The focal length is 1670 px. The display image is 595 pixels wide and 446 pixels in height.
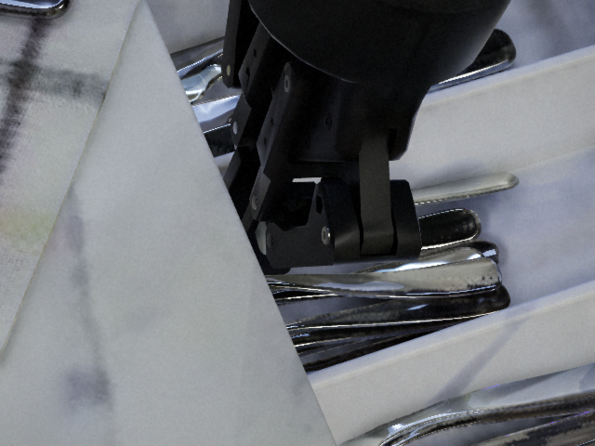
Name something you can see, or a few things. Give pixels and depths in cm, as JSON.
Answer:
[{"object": "silver utensil", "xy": [568, 382], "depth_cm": 58.9}]

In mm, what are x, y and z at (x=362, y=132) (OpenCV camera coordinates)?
(18, -25, 456)

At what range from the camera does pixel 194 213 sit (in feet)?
1.43

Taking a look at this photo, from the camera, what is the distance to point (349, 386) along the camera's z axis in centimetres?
55.0

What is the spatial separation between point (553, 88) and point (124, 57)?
0.22 metres

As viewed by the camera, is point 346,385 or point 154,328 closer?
point 154,328

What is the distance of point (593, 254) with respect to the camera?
63.0 centimetres

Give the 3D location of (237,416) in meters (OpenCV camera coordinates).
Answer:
(-0.015, 0.047, 0.405)

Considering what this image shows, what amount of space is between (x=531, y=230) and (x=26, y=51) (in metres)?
0.25

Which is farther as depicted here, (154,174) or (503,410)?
(503,410)

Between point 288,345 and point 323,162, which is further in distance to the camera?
point 323,162

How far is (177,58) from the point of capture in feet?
2.20

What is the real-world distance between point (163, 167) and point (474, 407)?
7.10 inches

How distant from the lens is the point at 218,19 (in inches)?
26.36

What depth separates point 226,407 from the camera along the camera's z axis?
1.333ft

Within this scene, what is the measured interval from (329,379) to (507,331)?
64mm

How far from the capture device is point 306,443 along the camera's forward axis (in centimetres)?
40.2

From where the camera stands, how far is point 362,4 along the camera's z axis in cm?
42.1
